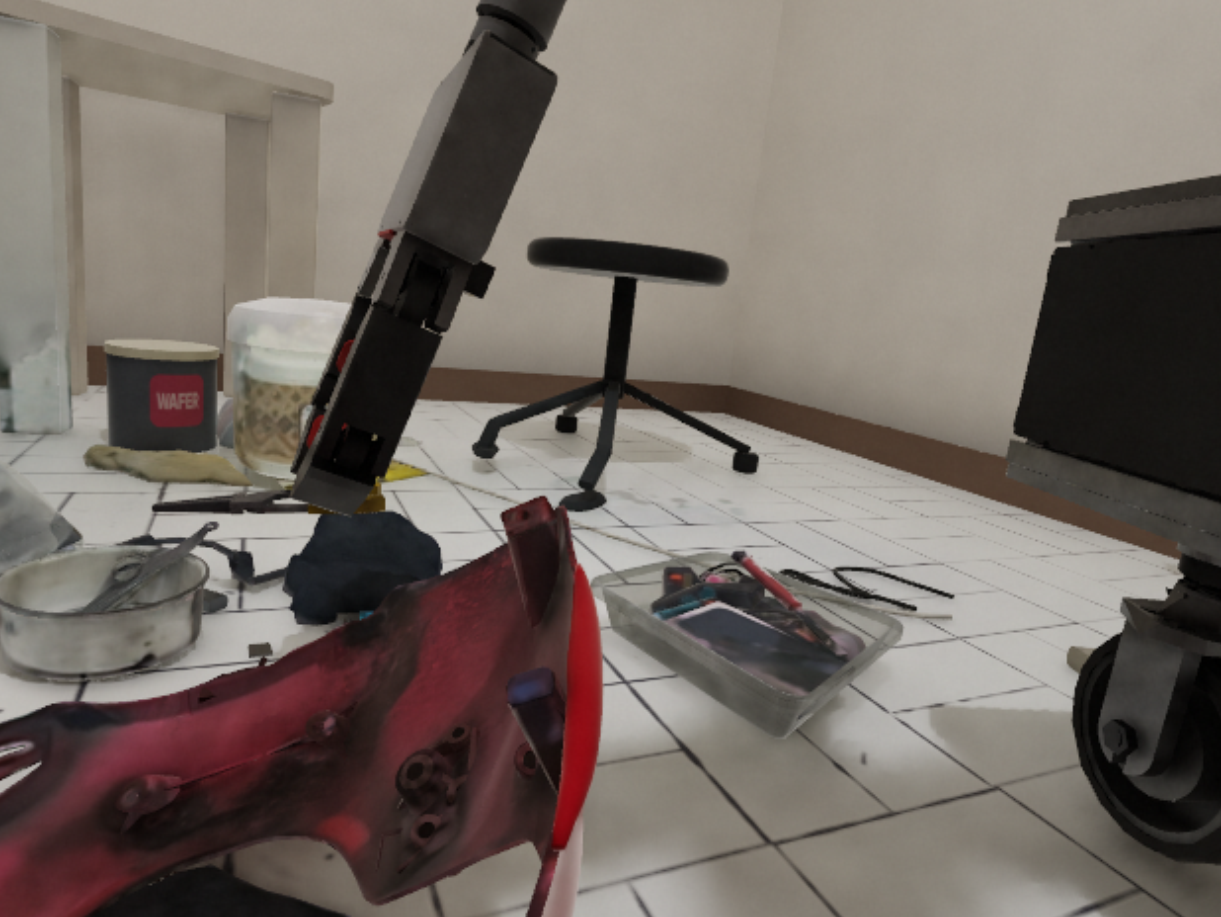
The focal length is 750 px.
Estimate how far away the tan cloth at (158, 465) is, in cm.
111.8
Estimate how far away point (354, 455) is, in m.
0.428
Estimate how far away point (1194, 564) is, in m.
0.448
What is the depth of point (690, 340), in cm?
231.1
